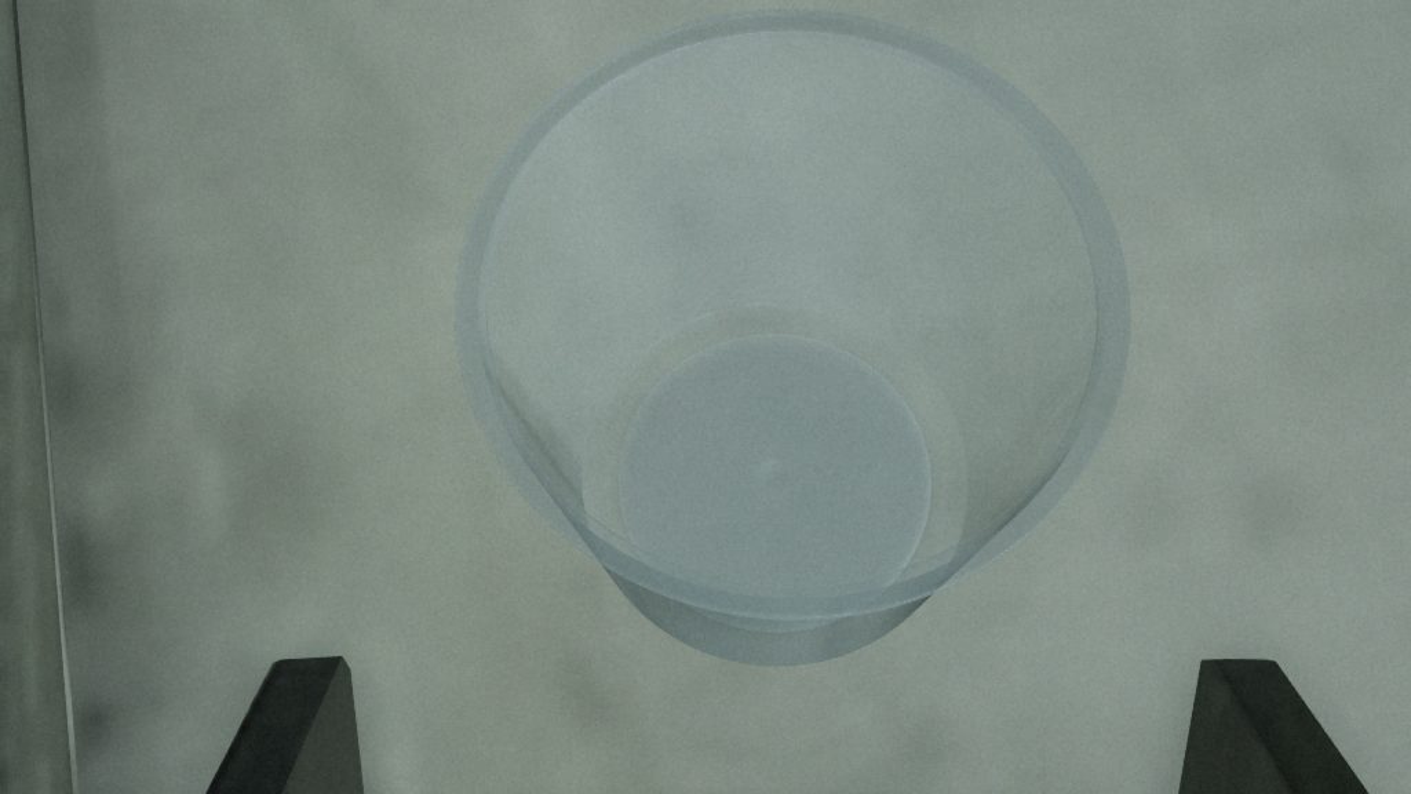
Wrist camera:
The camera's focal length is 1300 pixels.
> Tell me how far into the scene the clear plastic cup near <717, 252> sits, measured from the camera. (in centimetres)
Somewhere near 18.8 centimetres.
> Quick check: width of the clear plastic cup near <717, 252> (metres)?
About 0.069 metres.
